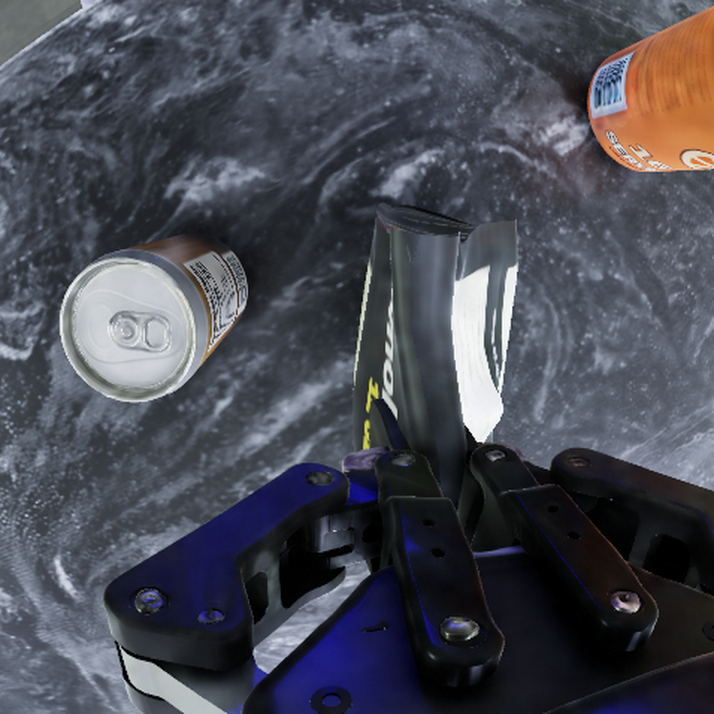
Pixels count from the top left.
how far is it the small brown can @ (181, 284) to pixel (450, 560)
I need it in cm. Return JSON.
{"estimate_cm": 14.4}
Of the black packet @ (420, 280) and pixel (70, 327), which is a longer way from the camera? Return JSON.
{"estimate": "pixel (70, 327)"}
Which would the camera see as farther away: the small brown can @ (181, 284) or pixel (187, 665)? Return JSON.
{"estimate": "small brown can @ (181, 284)"}
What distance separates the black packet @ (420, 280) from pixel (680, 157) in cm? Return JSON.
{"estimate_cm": 16.5}
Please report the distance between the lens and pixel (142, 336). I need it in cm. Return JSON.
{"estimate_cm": 19.7}
